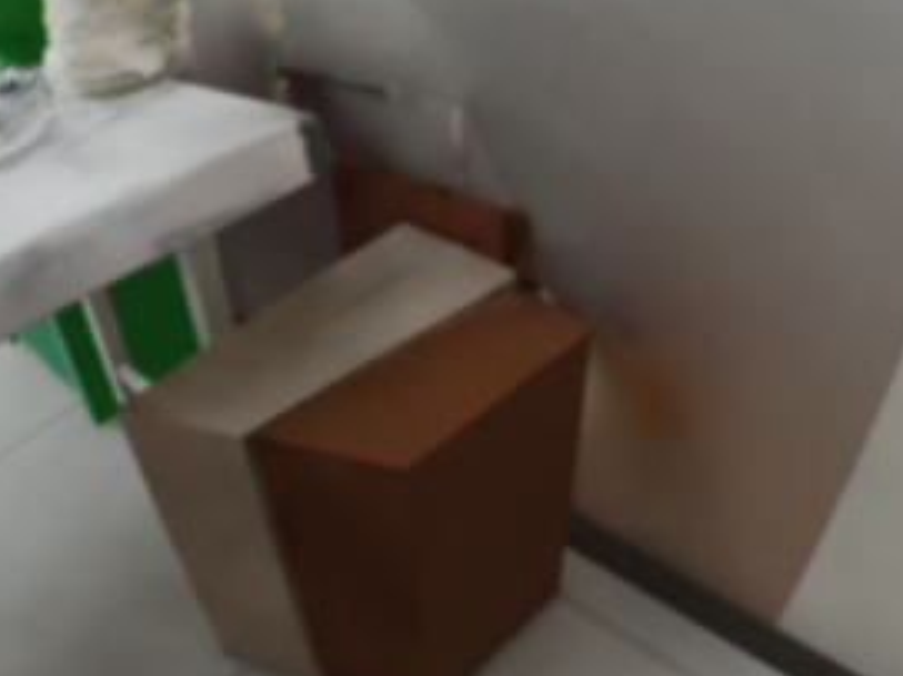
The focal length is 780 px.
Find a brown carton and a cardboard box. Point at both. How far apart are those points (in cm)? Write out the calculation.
Brown carton: pixel (474, 494), depth ≈ 84.7 cm
Cardboard box: pixel (254, 614), depth ≈ 101.2 cm
Offset in the image plane ≈ 34.2 cm
Depth offset = 101.2 - 84.7 = 16.5 cm
Distance = sqrt(offset in the image plane^2 + depth offset^2) = sqrt(34.2^2 + 16.5^2) = 38.0 cm
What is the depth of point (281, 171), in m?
0.741
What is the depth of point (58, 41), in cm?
79.1
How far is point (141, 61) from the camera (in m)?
0.815
